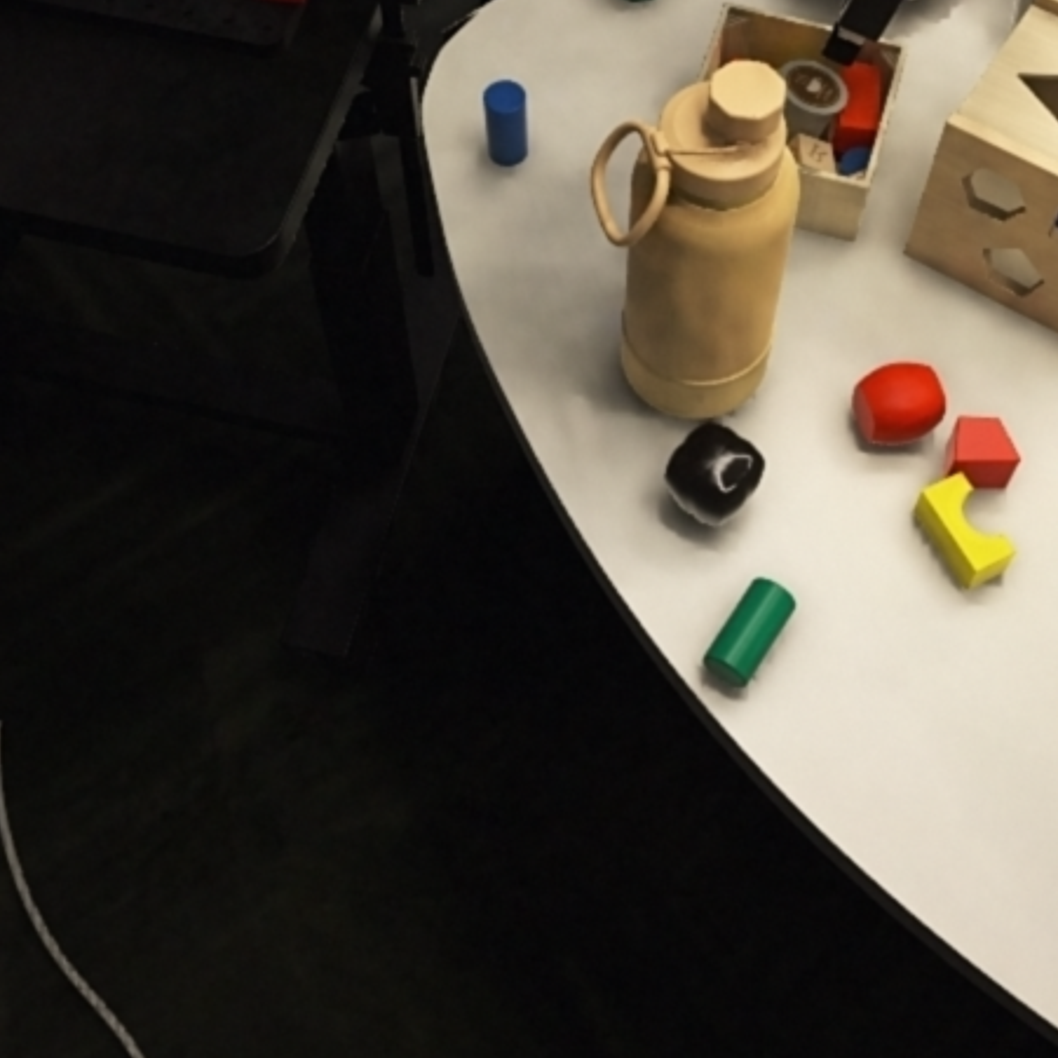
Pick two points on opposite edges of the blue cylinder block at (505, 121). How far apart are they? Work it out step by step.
Actual size ≈ 6.3 cm
Edges: (505, 79), (505, 166)
Apparent size = 166 - 79 = 87 px
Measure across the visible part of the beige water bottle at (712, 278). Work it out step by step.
Actual size ≈ 9.1 cm
Edges: (626, 262), (780, 291)
Apparent size = sqrt((780 - 626)^2 + (291 - 262)^2) = 157 px
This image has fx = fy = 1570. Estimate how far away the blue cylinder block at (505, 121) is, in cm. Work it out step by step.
Depth = focal length * actual size / apparent size = 1570 * 6.3 / 87 = 113.7 cm
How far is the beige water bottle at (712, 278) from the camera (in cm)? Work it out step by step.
Depth = focal length * actual size / apparent size = 1570 * 9.1 / 157 = 91.0 cm
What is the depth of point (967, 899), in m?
0.857
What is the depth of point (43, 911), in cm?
156.9
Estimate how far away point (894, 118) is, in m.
1.131
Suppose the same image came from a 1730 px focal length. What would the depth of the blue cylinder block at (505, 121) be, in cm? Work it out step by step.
Depth = focal length * actual size / apparent size = 1730 * 6.3 / 87 = 125.3 cm
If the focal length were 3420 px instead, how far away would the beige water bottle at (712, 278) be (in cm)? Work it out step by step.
Depth = focal length * actual size / apparent size = 3420 * 9.1 / 157 = 198.2 cm
